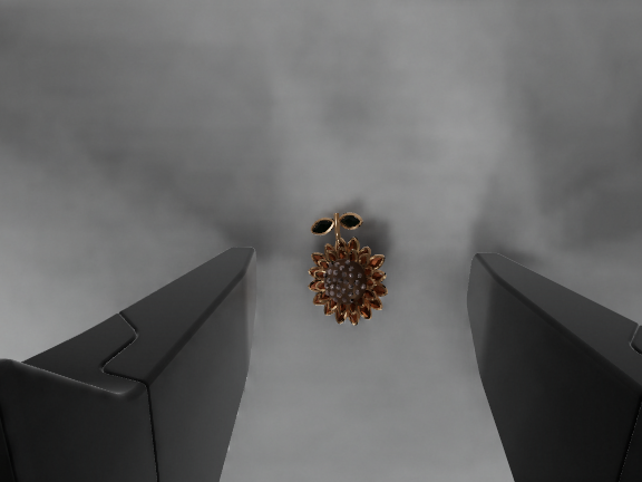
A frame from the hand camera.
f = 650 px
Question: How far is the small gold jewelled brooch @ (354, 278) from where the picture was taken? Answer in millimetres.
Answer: 110 mm.

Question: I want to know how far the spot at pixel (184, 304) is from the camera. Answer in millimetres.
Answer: 81 mm.

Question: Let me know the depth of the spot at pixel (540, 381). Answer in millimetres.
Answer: 82 mm.

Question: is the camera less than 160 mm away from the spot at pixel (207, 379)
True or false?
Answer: True.

